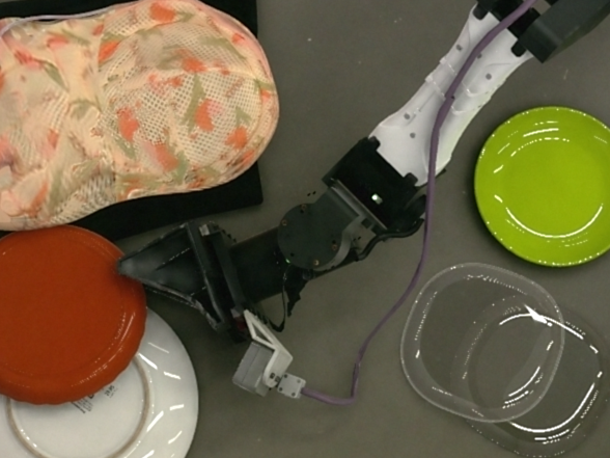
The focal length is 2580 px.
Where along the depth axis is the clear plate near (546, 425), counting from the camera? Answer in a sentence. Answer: It's about 2.35 m away.
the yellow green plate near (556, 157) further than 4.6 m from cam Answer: no
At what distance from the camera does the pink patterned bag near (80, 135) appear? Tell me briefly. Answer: Around 2.36 m.
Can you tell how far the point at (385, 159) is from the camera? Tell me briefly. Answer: Somewhere near 2.32 m.
